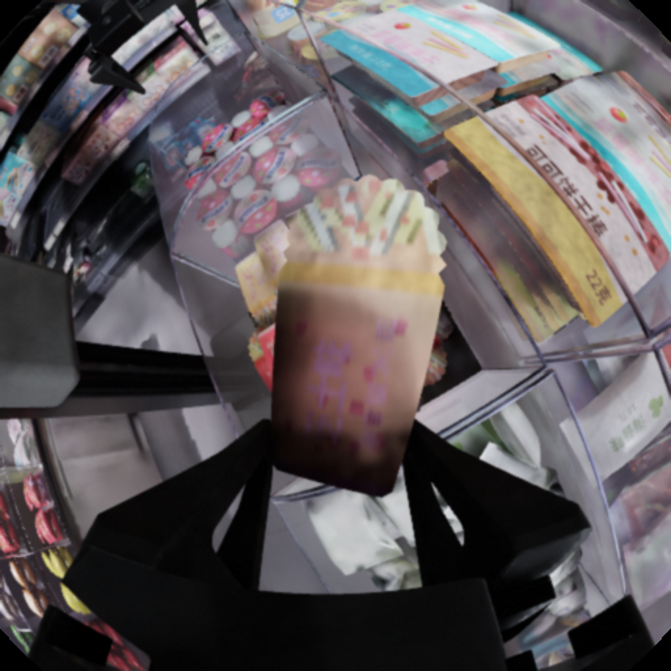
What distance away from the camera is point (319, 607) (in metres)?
0.030

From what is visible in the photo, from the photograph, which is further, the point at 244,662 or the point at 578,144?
the point at 578,144

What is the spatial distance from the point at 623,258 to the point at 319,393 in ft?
0.501

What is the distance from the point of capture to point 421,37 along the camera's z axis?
0.460 ft

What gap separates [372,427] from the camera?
98 millimetres

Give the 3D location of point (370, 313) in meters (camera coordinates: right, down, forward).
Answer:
(0.011, -0.007, 0.099)

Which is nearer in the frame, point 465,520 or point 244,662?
point 244,662

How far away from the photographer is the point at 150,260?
1503 millimetres

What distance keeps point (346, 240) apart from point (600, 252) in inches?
3.59

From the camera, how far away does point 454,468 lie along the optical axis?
64 mm

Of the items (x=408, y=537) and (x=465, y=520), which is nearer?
(x=465, y=520)

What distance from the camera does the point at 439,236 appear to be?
9.3cm

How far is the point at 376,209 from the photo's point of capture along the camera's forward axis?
99 mm

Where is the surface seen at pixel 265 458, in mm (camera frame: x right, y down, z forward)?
(-25, 43, 100)

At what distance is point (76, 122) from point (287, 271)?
1.375m

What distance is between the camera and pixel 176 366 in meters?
0.607

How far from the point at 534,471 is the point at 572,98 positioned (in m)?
0.291
